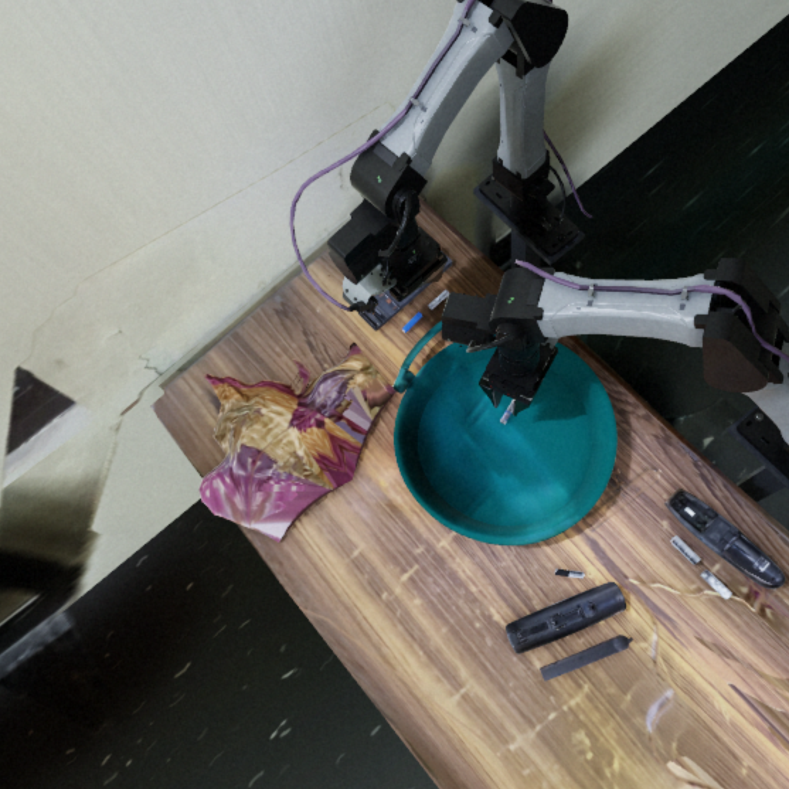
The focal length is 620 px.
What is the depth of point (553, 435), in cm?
101.3
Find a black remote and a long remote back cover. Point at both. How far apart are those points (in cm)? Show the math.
Black remote: at (555, 619), depth ~ 94.2 cm
Long remote back cover: at (571, 663), depth ~ 93.0 cm
Gap across the image ~ 6.6 cm
Depth gap = 94.2 - 93.0 = 1.2 cm
Total distance = sqrt(gap across the image**2 + depth gap**2) = sqrt(6.6**2 + 1.2**2) = 6.7 cm
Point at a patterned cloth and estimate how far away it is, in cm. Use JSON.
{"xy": [286, 432], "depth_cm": 104.3}
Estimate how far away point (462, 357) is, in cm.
104.7
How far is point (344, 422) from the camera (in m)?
1.051
